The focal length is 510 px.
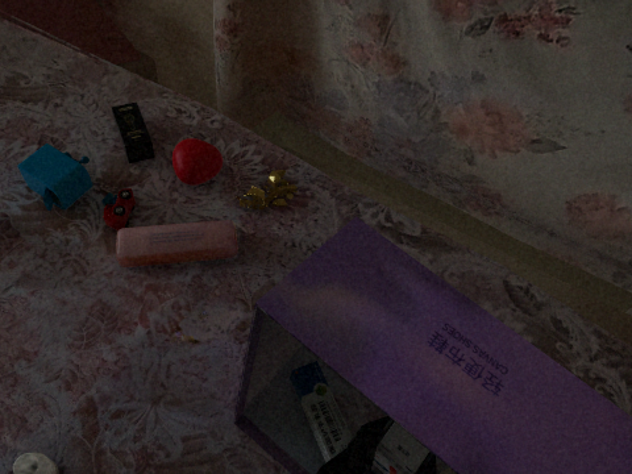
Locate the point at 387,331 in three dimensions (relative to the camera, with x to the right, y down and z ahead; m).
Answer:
(0.053, 0.070, 0.384)

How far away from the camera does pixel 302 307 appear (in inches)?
15.16

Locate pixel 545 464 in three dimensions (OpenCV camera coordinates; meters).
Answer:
(0.150, 0.148, 0.343)

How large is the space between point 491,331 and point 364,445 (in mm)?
182

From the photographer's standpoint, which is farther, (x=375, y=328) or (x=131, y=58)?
(x=131, y=58)

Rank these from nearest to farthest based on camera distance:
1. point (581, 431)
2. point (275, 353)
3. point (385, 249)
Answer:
1. point (581, 431)
2. point (385, 249)
3. point (275, 353)

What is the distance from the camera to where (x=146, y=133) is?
732 millimetres

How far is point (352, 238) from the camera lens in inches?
17.01

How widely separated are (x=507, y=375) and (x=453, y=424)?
0.201ft

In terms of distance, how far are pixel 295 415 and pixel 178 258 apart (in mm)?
241

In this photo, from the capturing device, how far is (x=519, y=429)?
35.4 cm

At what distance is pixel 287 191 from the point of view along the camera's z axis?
749 millimetres

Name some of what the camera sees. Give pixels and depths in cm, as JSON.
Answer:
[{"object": "pink case", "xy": [213, 241], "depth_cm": 64.9}, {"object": "blue pencil sharpener", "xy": [44, 175], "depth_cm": 65.4}, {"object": "black carton", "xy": [140, 150], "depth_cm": 73.3}, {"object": "gold ornament", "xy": [278, 174], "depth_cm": 75.3}]

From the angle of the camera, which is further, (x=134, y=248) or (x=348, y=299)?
(x=134, y=248)

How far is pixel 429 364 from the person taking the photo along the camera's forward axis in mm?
373

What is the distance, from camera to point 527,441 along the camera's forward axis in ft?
1.148

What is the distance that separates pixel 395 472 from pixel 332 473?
10.6 cm

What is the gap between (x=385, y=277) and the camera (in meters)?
0.414
